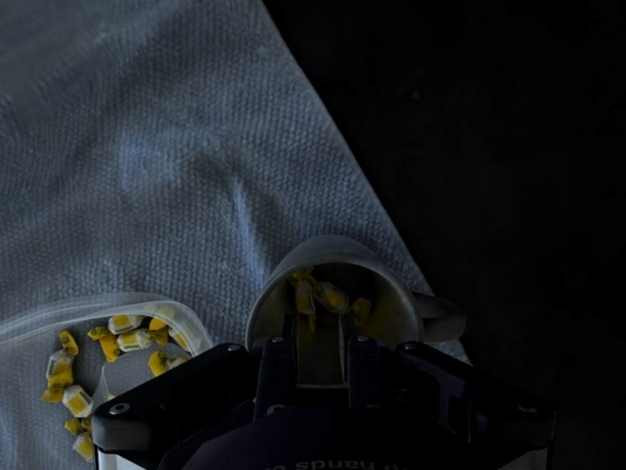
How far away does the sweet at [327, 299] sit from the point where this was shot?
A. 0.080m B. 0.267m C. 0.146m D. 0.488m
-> B.
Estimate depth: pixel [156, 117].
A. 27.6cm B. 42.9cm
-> A.
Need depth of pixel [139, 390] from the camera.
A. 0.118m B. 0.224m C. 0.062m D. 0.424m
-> A.
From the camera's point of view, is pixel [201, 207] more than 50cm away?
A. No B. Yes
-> A.
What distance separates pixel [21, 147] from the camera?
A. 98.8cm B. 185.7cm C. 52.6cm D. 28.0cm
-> D.
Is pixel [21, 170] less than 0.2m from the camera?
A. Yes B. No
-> B.
